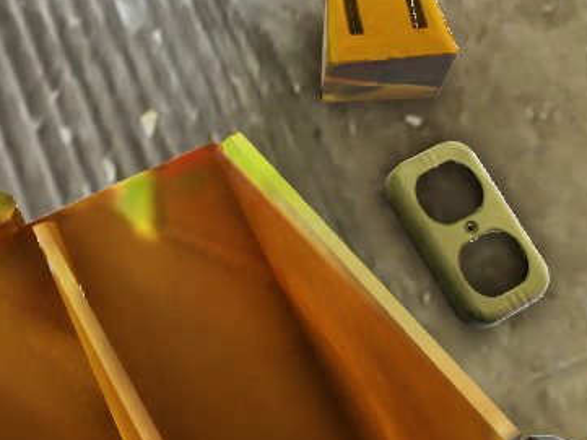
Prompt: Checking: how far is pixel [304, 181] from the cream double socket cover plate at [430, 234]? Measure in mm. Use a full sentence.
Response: The direct distance between pixel [304, 181] and the cream double socket cover plate at [430, 234] works out to 63 millimetres.

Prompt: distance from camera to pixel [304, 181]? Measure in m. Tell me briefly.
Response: The distance between the lens and pixel [304, 181] is 0.435 metres.

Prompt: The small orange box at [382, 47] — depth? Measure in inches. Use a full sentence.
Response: Looking through the camera, the small orange box at [382, 47] is about 16.3 inches away.

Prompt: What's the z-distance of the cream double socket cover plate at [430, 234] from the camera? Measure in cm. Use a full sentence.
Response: Measured from the camera, the cream double socket cover plate at [430, 234] is 43.0 centimetres away.

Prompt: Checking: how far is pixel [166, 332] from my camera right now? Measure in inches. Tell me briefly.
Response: Pixel [166, 332] sits 5.0 inches from the camera.

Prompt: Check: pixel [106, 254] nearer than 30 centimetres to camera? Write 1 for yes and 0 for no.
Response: 1

